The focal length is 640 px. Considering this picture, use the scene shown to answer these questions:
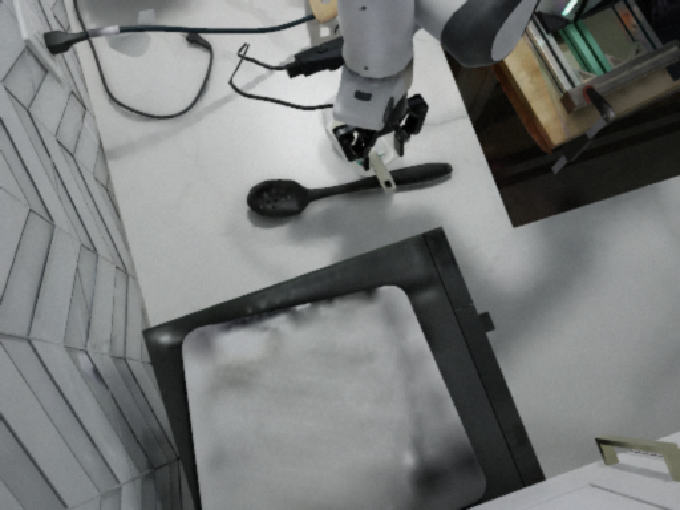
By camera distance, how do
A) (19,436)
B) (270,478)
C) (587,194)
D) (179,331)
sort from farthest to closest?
(587,194), (179,331), (270,478), (19,436)

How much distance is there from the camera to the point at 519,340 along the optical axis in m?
1.066

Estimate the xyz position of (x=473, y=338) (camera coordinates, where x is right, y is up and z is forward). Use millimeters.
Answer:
(153, -95, 734)

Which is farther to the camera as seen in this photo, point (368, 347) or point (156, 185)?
point (156, 185)

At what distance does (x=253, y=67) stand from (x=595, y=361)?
0.784 metres

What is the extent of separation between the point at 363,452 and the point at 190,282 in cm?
50.4

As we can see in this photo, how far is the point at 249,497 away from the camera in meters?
0.658

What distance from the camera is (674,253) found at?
111.1 cm

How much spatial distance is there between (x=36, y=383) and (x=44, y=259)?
6.44 inches

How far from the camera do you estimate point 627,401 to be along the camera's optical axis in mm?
1052

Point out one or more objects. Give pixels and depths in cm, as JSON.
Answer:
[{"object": "power cord", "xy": [190, 36], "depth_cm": 114.3}, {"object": "white utensil", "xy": [380, 168], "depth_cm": 103.5}, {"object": "black slotted spoon", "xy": [260, 193], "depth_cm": 108.5}]

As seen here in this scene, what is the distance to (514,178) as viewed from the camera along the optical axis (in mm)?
2096

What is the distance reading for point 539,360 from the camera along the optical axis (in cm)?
106.0

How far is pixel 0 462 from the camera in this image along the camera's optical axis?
0.445 meters

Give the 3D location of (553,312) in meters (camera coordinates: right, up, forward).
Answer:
(0.360, -0.098, 1.079)

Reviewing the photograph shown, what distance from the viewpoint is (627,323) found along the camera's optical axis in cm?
108.0

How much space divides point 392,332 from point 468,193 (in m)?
0.490

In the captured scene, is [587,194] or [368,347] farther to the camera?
[587,194]
